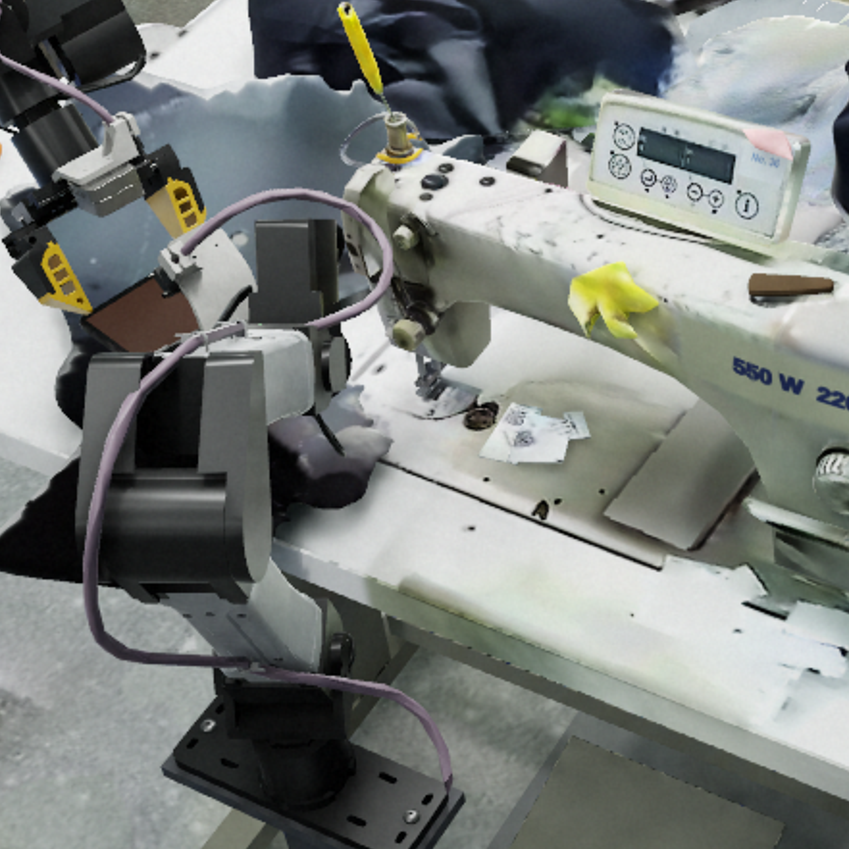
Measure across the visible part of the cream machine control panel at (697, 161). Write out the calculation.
Actual span ≈ 8.2 cm
Opposite edges: (681, 223), (710, 111)
Apparent span = sqrt((710 - 681)^2 + (223 - 111)^2) = 116 px
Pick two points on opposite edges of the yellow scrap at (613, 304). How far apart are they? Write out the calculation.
Actual span ≈ 5.7 cm
Opposite edges: (594, 269), (633, 338)
Apparent span = sqrt((633 - 594)^2 + (338 - 269)^2) = 79 px
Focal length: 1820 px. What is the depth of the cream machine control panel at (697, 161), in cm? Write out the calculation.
Depth = focal length * actual span / apparent span = 1820 * 8.2 / 116 = 128.7 cm
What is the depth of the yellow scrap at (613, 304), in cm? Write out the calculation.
Depth = focal length * actual span / apparent span = 1820 * 5.7 / 79 = 131.3 cm
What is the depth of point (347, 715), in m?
1.24
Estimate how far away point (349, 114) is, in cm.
175.9
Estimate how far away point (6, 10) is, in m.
1.33
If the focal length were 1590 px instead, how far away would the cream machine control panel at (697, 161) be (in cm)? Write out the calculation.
Depth = focal length * actual span / apparent span = 1590 * 8.2 / 116 = 112.4 cm
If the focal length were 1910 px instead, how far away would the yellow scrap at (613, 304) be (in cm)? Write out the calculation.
Depth = focal length * actual span / apparent span = 1910 * 5.7 / 79 = 137.8 cm
